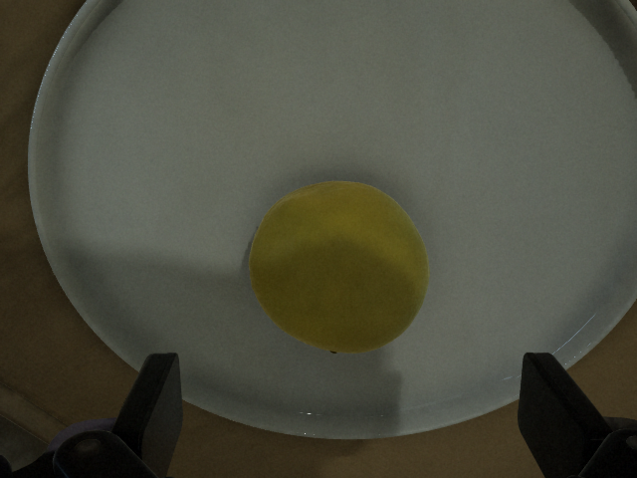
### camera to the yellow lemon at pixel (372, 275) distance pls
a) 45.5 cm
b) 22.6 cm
b

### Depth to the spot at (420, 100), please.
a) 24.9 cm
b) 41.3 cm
a

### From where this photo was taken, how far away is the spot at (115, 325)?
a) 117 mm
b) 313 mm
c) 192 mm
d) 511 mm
b

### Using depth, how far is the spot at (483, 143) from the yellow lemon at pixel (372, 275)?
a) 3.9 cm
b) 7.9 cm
b

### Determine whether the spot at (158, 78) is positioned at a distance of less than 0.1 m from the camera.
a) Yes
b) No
b

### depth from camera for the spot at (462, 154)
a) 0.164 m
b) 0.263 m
b

